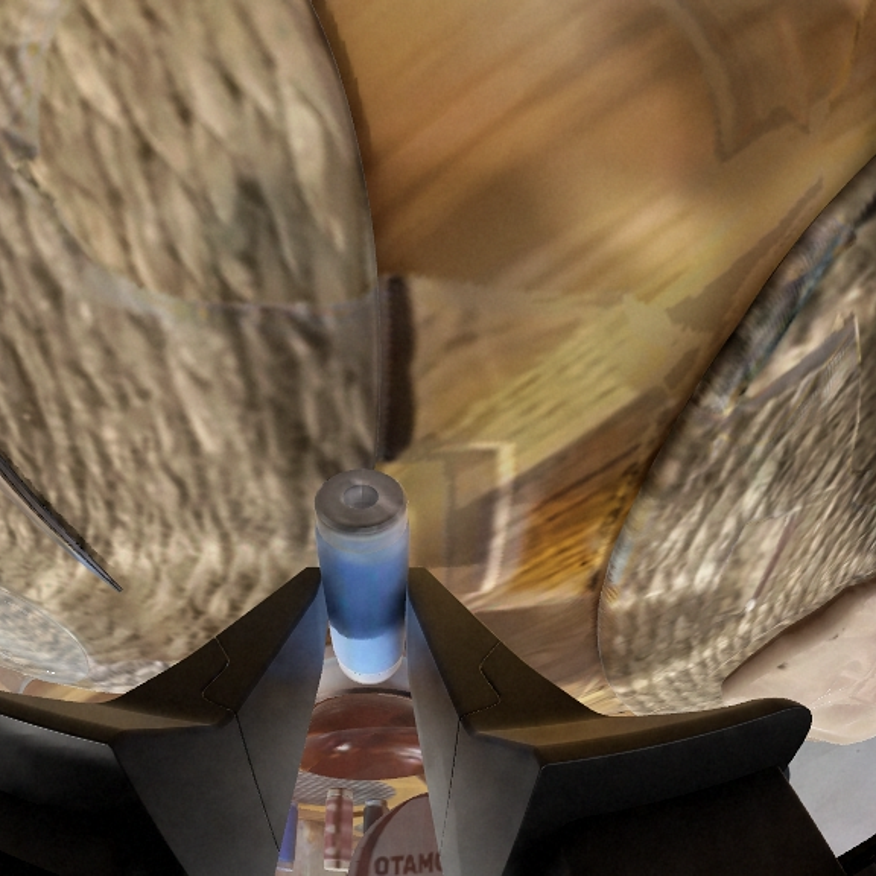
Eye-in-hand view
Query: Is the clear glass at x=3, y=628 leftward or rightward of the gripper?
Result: Left for the clear glass at x=3, y=628.
